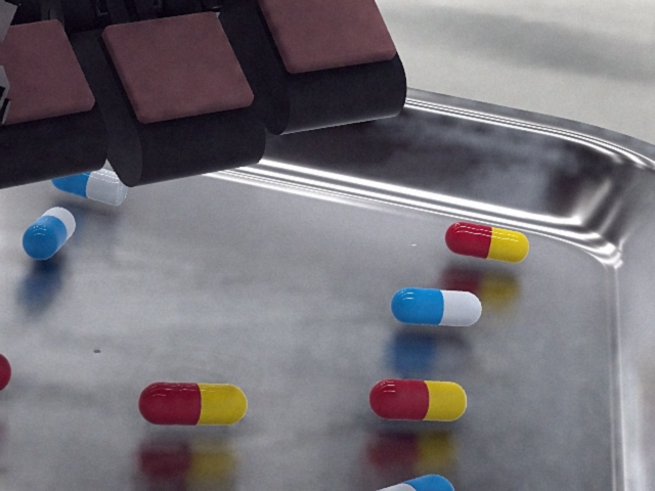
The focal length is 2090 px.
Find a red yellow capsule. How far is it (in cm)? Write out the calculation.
Location: (163, 400)
Endpoints: (138, 403), (247, 403)
Apparent size = 247 - 138 = 109 px
Actual size ≈ 1.9 cm
Depth = focal length × actual size / apparent size = 2090 × 1.9 / 109 = 36.4 cm
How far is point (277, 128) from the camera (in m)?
0.399
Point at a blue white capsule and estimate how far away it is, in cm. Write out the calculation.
Location: (460, 314)
Endpoints: (390, 304), (481, 310)
Apparent size = √((481 - 390)² + (310 - 304)²) = 91 px
Actual size ≈ 2.0 cm
Depth = focal length × actual size / apparent size = 2090 × 2.0 / 91 = 45.9 cm
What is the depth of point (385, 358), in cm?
41.5
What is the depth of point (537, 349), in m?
0.435
